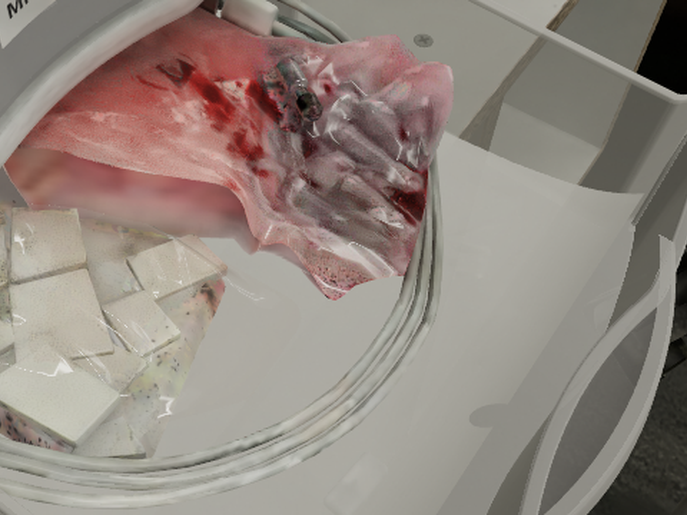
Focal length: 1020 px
Can you tell if the point at (278,471) is more than 450 mm away from the camera?
no
So how far away from us is the point at (670,13) in this picture?
approximately 1119 mm
Depth to the point at (109,504), please.
approximately 190 mm
Which is at a greater distance from the camera, the point at (108,40) or the point at (229,129)?
the point at (229,129)
How far is the point at (62,168) from where the picture was taken?
approximately 204 mm
Where along the depth axis is the point at (59,155), counting from the camera?
approximately 201 mm
